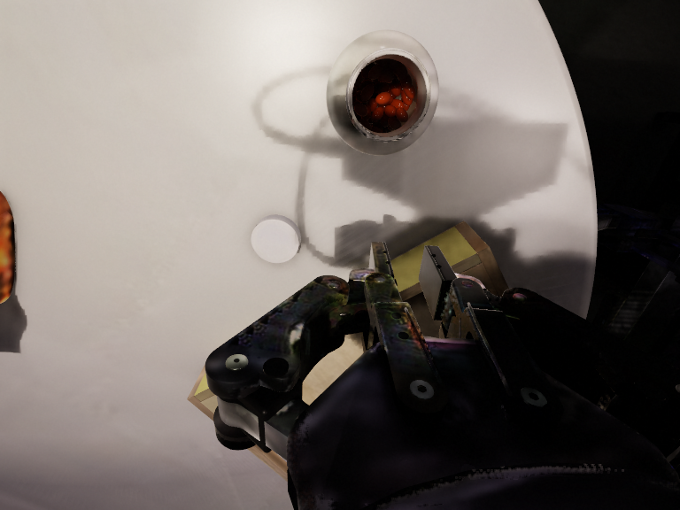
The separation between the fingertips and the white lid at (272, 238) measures 126 millimeters.
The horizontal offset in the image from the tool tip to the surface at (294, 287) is 78 millimeters left.
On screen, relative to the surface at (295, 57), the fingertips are lower.
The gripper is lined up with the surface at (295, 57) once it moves 66 millimeters left and 103 millimeters up.
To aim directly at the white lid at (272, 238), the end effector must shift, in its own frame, down.
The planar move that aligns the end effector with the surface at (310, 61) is 56 millimeters left and 101 millimeters up.
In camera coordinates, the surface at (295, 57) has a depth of 212 millimeters.
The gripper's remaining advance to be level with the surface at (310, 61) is 94 millimeters.
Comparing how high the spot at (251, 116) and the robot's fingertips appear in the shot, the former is higher.
